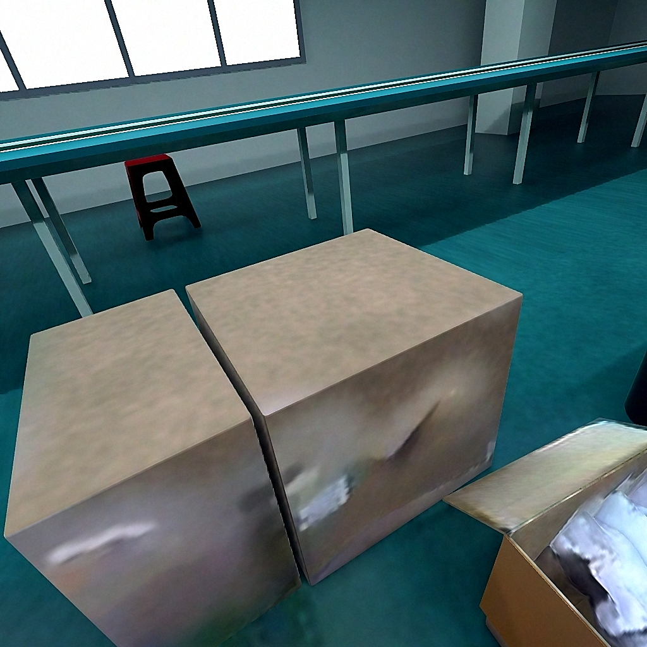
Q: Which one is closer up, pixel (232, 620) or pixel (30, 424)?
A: Pixel (30, 424) is nearer.
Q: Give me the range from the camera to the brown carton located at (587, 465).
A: Roughly 58.4 centimetres from the viewpoint.
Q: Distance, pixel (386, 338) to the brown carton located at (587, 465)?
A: About 35.5 centimetres apart.
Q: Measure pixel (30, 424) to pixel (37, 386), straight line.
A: Approximately 9.0 centimetres.
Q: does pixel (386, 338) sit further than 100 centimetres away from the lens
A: Nope.
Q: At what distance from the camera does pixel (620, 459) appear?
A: The camera is 57.0 centimetres from pixel (620, 459).
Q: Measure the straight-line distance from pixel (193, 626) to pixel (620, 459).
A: The distance is about 69.5 centimetres.
